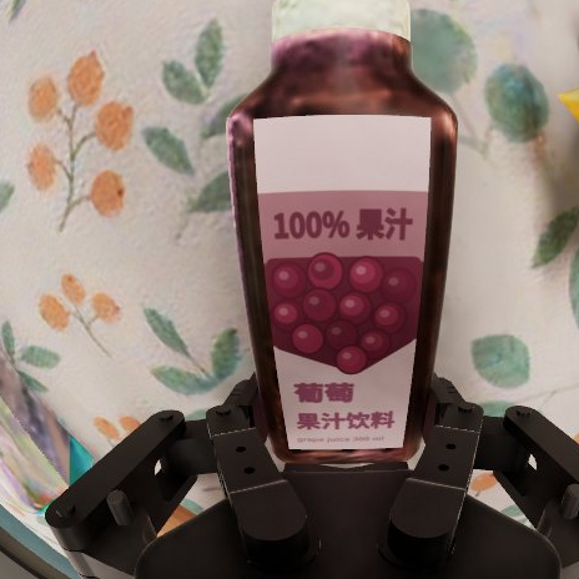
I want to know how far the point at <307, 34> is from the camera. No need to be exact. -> 7 cm
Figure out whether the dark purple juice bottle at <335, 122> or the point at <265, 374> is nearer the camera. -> the dark purple juice bottle at <335, 122>
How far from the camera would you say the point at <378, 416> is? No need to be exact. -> 12 cm
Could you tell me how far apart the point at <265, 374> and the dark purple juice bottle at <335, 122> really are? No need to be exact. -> 8 cm
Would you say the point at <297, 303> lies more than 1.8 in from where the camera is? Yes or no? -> yes
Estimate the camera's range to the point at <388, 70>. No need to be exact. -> 8 cm
